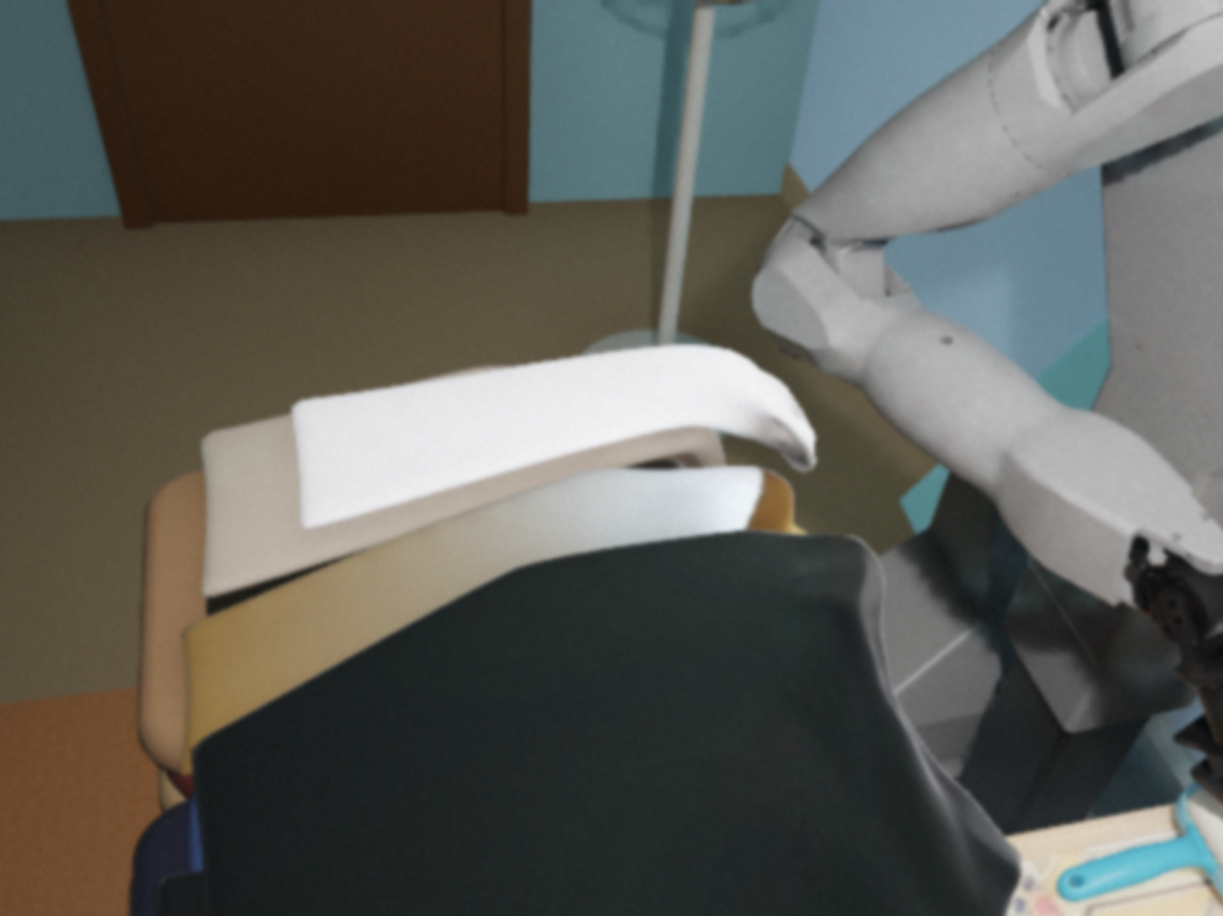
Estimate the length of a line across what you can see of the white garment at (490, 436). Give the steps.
True size ≈ 30.7 cm
Endpoints: (298, 459), (795, 401)
Apparent size = √((795 − 298)² + (459 − 401)²) = 500 px
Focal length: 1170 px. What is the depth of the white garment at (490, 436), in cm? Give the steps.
Depth = focal length × true size ÷ apparent size = 1170 × 30.7 ÷ 500 = 71.8 cm
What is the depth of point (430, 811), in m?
0.512
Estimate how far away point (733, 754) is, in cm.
52.1
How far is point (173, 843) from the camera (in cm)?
62.0
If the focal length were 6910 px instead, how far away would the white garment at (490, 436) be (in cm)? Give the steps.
Depth = focal length × true size ÷ apparent size = 6910 × 30.7 ÷ 500 = 424.3 cm
